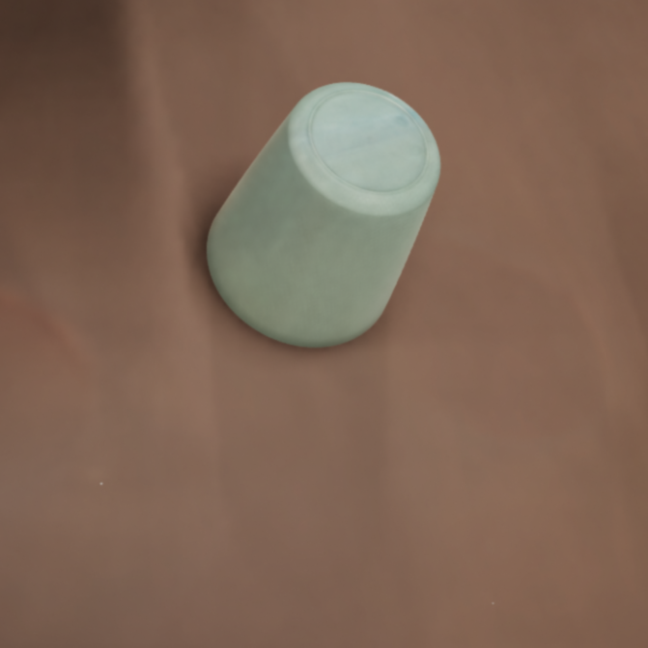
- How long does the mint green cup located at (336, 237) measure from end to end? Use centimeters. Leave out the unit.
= 10.4
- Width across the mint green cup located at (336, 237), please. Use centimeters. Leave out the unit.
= 6.7
